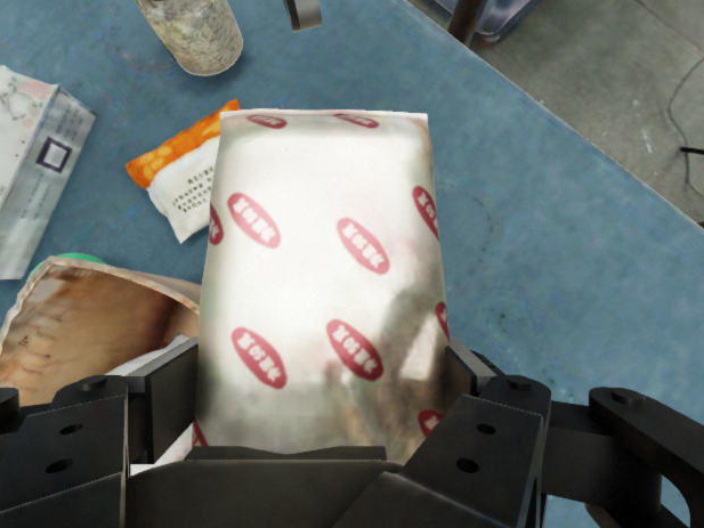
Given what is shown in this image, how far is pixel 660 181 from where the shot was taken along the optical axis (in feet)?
3.631

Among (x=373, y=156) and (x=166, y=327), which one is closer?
(x=373, y=156)

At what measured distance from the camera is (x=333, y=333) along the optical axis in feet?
0.304

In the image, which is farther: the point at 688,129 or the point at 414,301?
the point at 688,129

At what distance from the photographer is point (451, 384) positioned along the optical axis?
0.302 feet

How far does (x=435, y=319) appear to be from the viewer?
0.100 metres

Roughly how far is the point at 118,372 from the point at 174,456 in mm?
98

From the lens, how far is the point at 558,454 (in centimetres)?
6.2

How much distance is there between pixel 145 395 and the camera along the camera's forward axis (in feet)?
0.254

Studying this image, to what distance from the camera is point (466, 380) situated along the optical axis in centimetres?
8.0

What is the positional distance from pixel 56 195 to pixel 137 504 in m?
0.416

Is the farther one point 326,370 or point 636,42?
point 636,42

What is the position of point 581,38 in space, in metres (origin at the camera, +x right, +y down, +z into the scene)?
(0.844, -0.831, 1.160)

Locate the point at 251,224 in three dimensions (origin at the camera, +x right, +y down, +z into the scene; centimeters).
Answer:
(-3.0, -1.2, 9.7)

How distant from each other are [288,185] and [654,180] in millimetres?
1504

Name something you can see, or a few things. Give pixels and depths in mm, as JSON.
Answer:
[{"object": "jar", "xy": [191, 25], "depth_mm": 278}]

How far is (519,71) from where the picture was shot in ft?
3.769
